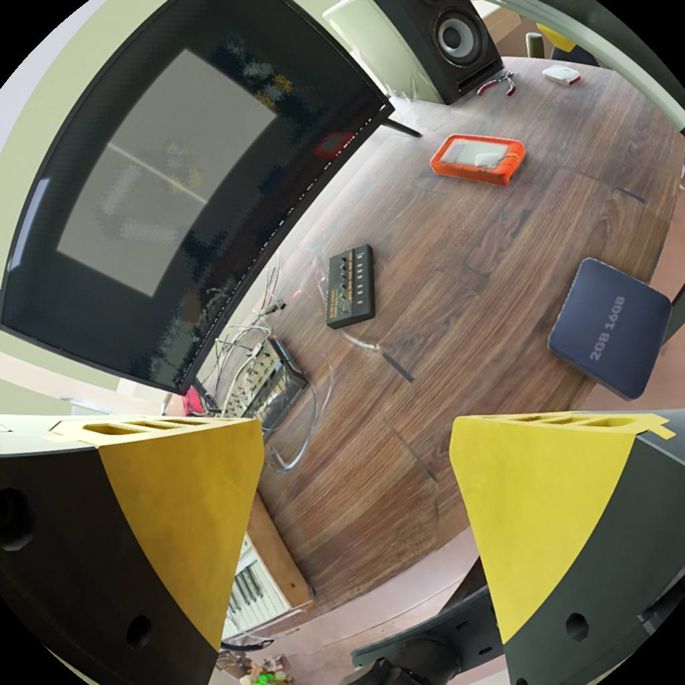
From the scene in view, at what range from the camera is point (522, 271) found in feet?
0.87

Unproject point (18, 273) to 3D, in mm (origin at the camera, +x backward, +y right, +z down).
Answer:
(-248, -513, -110)

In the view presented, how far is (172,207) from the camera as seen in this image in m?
0.36

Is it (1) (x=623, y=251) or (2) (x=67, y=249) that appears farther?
(2) (x=67, y=249)

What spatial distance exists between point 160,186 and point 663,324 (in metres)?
0.61

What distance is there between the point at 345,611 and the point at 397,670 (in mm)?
1258

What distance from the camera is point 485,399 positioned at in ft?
0.83

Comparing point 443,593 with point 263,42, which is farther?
point 443,593

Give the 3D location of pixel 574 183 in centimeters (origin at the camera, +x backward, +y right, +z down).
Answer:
(-23.9, 28.2, -19.2)

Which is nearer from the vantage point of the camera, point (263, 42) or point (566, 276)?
point (566, 276)

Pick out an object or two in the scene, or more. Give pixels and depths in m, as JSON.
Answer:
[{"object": "black television", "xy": [135, 151], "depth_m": 0.280}, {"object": "small black synth", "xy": [350, 298], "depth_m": 0.378}, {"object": "speaker", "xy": [428, 61], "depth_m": 0.319}, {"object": "orange hard drive", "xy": [475, 152], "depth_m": 0.321}, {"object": "dark rounded square slab", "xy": [613, 332], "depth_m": 0.174}]

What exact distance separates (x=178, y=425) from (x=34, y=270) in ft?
1.70

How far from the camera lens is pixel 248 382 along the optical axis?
17.46 inches

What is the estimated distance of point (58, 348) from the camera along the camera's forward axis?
13.69 inches

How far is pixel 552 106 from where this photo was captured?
0.894 feet

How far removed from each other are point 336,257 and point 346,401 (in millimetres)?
209

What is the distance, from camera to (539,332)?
238mm

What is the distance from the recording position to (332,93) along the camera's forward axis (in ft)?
1.21
